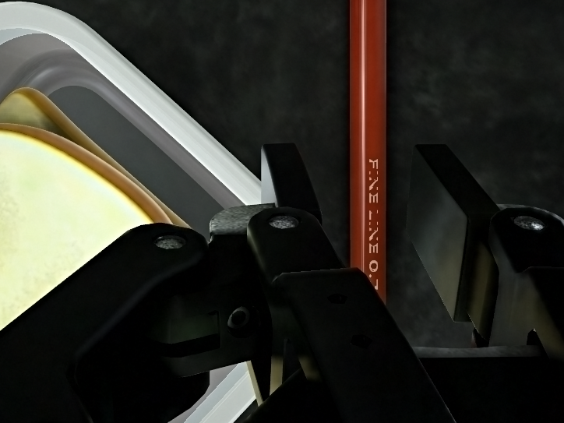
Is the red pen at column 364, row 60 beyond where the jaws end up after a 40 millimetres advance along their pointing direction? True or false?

True.

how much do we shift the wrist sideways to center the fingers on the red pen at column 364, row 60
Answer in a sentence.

Relative to the jaws, the side-to-side position of the red pen at column 364, row 60 is 21 millimetres to the right.

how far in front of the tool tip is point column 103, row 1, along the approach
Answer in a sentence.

The axial distance from the jaws to point column 103, row 1 is 123 millimetres.

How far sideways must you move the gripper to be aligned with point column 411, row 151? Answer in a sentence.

The lateral move that lines the hand up with point column 411, row 151 is 39 millimetres to the right.

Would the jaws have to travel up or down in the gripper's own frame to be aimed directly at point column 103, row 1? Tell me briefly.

Go up.

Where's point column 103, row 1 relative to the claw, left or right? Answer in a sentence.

Compared with the jaws, point column 103, row 1 is off to the left.

